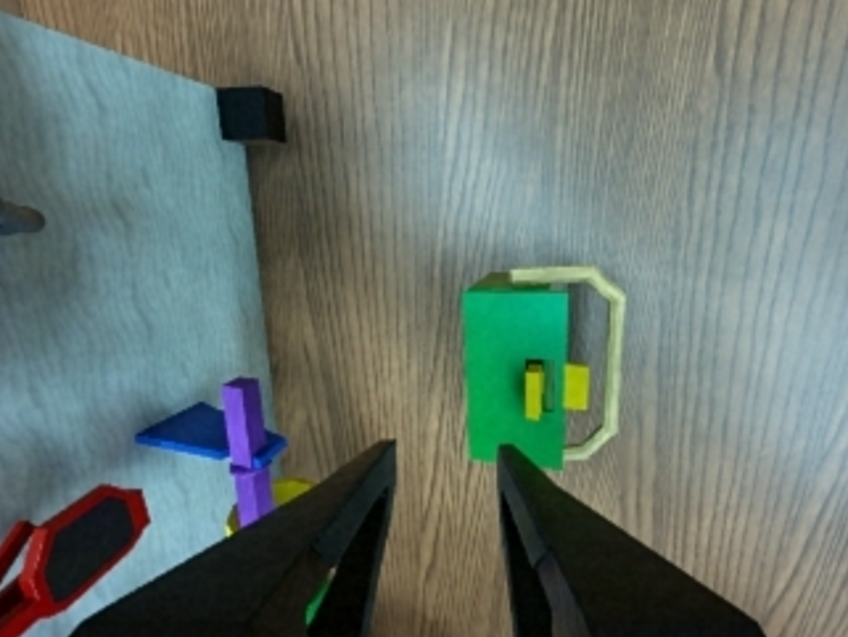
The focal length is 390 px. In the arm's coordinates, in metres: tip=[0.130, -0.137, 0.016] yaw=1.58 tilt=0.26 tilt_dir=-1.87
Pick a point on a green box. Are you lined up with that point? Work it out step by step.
Green box: pixel (534, 329)
Going straight down, the gripper lands at: (501, 350)
Error right in the image ≈ 0.018 m
Error up in the image ≈ 0.014 m
Image right, in the arm's axes = (cos(yaw), sin(yaw)) = (cos(1.58), sin(1.58)) = (-0.009, 1.000)
Image up, in the arm's axes = (-sin(yaw), cos(yaw)) = (-1.000, -0.009)
Move = error right * image right + error up * image up = 0.018 * (-0.009, 1.000) + 0.014 * (-1.000, -0.009) = (-0.014, 0.018) m
New position = tip + move = (0.130, -0.137) + (-0.014, 0.018) = (0.116, -0.119) m
Length of the move = sqrt((-0.014)^2 + 0.018^2) = 0.023 m
Lined up (within 0.02 m)? 0.023 >= 0.02, so no
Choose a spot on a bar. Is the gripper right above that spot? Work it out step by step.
Bar: pixel (244, 416)
Going straight down, the gripper lands at: (501, 350)
Error right in the image ≈ -0.141 m
Error up in the image ≈ -0.037 m
Image right, in the arm's axes = (cos(yaw), sin(yaw)) = (cos(1.58), sin(1.58)) = (-0.009, 1.000)
Image up, in the arm's axes = (-sin(yaw), cos(yaw)) = (-1.000, -0.009)
Move = error right * image right + error up * image up = -0.141 * (-0.009, 1.000) + (-0.037) * (-1.000, -0.009) = (0.038, -0.141) m
New position = tip + move = (0.130, -0.137) + (0.038, -0.141) = (0.168, -0.278) m
Length of the move = sqrt(0.038^2 + (-0.141)^2) = 0.146 m
Lined up (within 0.02 m)? 0.146 >= 0.02, so no
